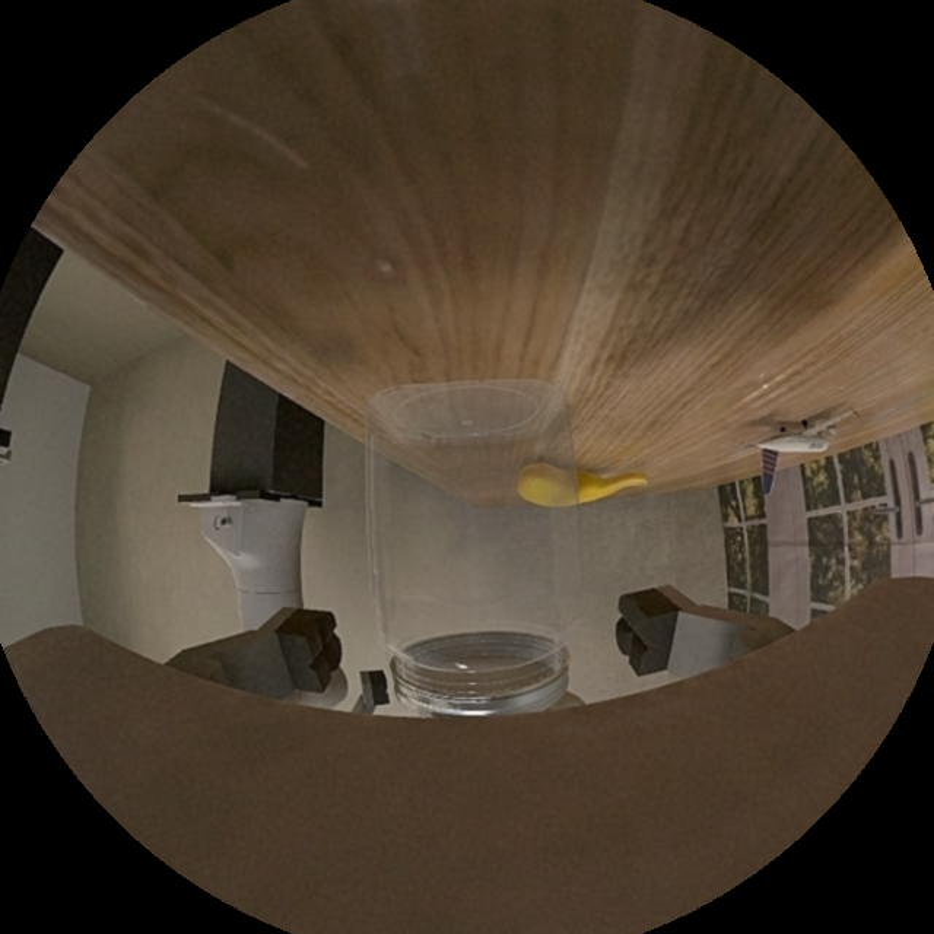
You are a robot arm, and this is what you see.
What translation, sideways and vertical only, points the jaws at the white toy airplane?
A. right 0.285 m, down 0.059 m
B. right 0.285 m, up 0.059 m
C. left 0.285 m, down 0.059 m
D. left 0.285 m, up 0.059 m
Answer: B
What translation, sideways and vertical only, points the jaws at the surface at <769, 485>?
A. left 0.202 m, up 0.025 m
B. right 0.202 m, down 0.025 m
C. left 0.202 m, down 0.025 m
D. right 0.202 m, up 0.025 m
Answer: D
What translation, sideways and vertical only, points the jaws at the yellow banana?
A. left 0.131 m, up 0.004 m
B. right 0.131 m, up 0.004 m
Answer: B
